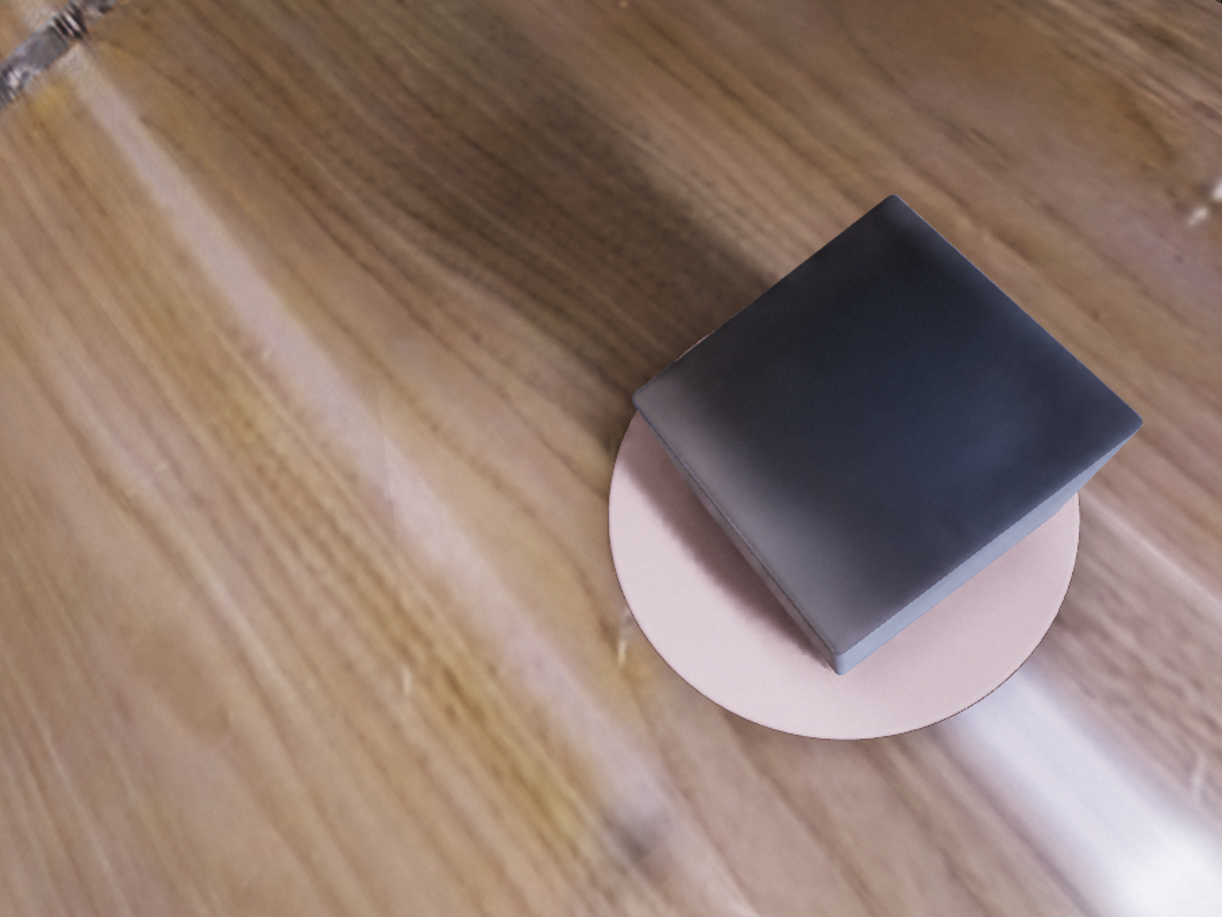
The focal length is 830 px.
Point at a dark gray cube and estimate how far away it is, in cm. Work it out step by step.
Pixel: (824, 397)
Edges: (731, 541), (1026, 312)
Size in pixels = √((1026 − 731)² + (541 − 312)²) = 373 px
True size ≈ 5.6 cm
Distance = focal length × true size / size in pixels = 830 × 5.6 / 373 = 12.5 cm
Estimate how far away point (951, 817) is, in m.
0.159
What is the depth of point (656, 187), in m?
0.215
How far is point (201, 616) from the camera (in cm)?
21.2
